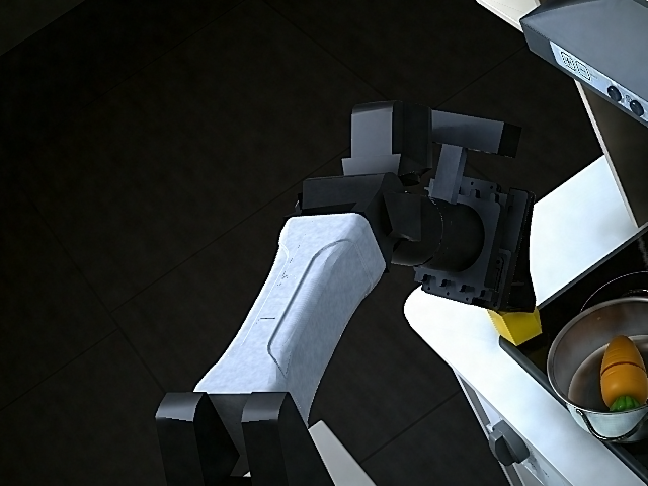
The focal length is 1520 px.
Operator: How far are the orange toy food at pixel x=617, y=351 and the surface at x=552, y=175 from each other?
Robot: 1.11 metres.
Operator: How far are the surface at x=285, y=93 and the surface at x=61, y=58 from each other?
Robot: 0.59 metres.
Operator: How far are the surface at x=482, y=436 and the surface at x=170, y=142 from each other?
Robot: 1.01 metres.
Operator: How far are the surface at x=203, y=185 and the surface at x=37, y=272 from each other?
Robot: 0.33 metres.
